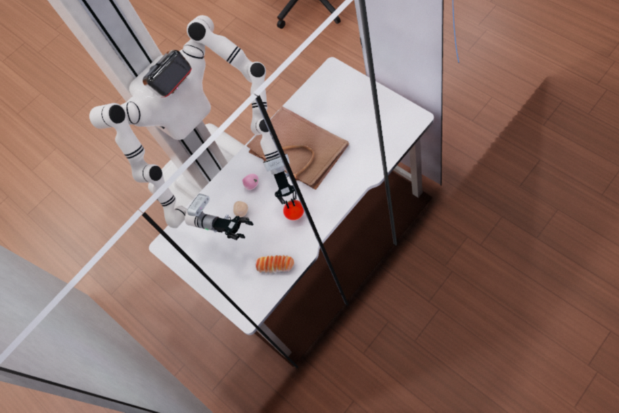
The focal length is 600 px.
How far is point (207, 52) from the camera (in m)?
3.94
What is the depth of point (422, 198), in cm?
326.1
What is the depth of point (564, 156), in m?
3.27
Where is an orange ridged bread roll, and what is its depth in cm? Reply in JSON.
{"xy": [281, 265], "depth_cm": 234.9}
